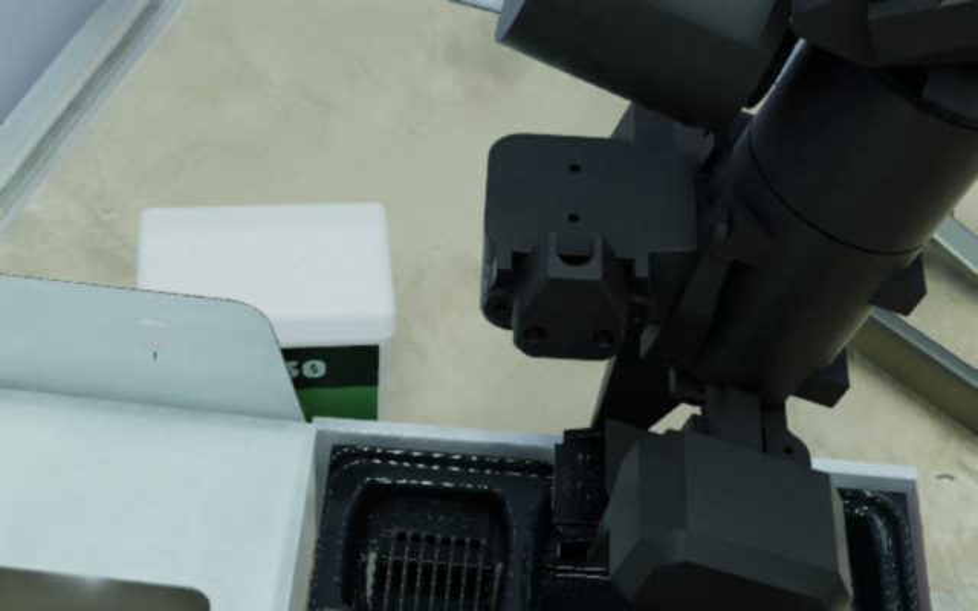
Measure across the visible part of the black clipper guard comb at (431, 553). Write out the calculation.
Physical size ≈ 4.6 cm
Edges: (365, 553), (503, 553)
Size in the image = 503 − 365 = 138 px
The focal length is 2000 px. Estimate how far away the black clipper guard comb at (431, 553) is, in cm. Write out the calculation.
Distance from the camera = focal length × physical size ÷ size in the image = 2000 × 4.6 ÷ 138 = 66.7 cm
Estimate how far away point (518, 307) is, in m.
0.52
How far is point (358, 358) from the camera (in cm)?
67.2
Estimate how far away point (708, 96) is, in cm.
49.0
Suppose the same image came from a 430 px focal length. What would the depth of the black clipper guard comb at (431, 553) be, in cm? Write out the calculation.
Distance from the camera = focal length × physical size ÷ size in the image = 430 × 4.6 ÷ 138 = 14.3 cm
